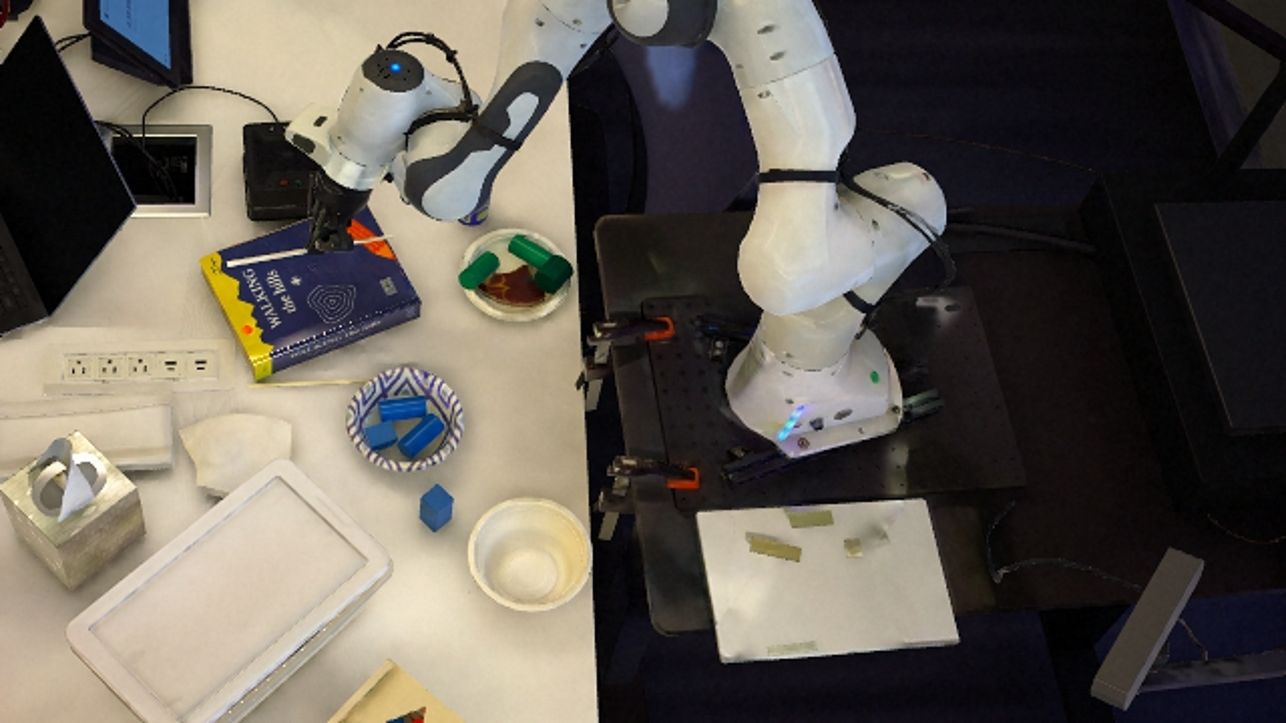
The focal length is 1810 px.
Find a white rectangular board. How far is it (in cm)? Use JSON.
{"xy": [798, 605], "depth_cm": 215.4}
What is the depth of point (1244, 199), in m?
2.489
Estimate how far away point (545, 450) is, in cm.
239.2
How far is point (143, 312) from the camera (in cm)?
241.2
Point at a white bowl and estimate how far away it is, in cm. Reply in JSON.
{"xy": [521, 561], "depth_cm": 229.9}
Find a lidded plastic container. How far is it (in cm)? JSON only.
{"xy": [234, 615], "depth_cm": 208.7}
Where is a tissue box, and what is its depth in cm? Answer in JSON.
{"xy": [35, 499], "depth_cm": 211.5}
